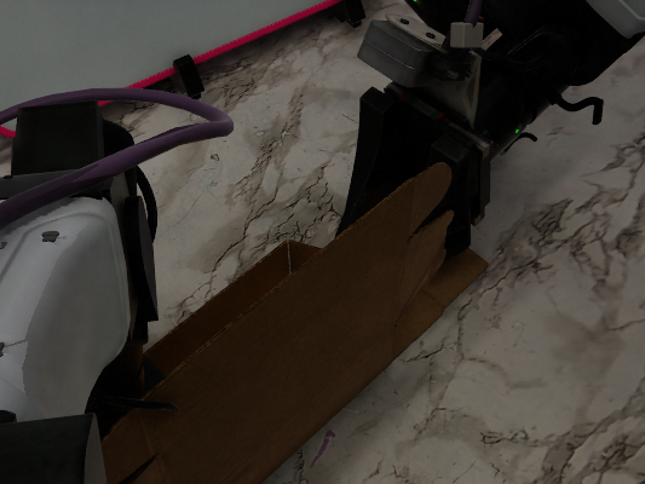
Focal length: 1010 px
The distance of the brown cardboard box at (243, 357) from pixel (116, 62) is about 14 inches.
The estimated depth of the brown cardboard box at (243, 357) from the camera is 19 inches.
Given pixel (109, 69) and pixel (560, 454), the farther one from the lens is pixel (109, 69).
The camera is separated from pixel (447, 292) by 27 inches.
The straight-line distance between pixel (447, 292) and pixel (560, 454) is 5 inches.
